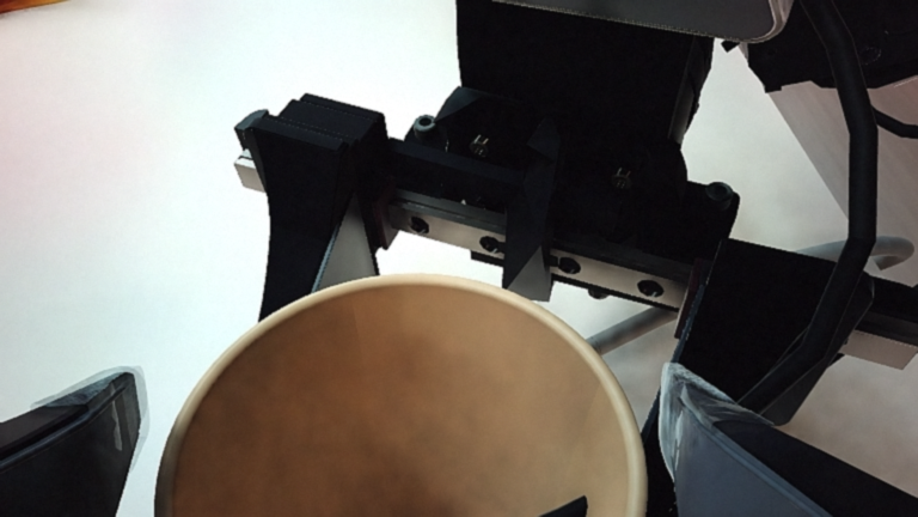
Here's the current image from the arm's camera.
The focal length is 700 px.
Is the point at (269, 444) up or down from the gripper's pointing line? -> down
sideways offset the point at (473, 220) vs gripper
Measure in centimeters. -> 1.3 cm right
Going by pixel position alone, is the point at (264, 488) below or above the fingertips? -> below
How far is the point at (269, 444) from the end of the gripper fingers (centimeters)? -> 4.3 cm
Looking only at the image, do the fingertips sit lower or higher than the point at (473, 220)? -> lower
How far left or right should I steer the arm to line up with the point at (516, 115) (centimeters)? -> 2.2 cm right
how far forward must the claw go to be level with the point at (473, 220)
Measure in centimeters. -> 7.1 cm
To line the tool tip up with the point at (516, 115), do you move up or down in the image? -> up
